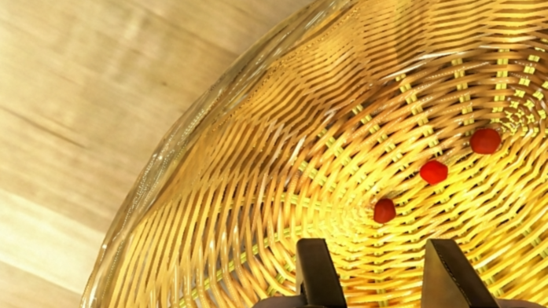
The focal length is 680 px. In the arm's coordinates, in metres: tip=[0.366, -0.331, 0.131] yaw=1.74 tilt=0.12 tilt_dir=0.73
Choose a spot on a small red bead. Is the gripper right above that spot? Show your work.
Small red bead: pixel (385, 213)
Going straight down, the gripper lands at: (323, 165)
Error right in the picture ≈ 0.020 m
Error up in the picture ≈ -0.014 m
Picture right, in the arm's axes = (cos(yaw), sin(yaw)) = (cos(1.74), sin(1.74)) = (-0.168, 0.986)
Picture up, in the arm's axes = (-sin(yaw), cos(yaw)) = (-0.986, -0.168)
Move = error right × picture right + error up × picture up = 0.020 × (-0.168, 0.986) + (-0.014) × (-0.986, -0.168) = (0.010, 0.022) m
New position = tip + move = (0.366, -0.331) + (0.010, 0.022) = (0.376, -0.309) m
Distance to move = √(0.010² + 0.022²) = 0.024 m
Lined up (within 0.02 m)? 0.024 ≥ 0.02, so no
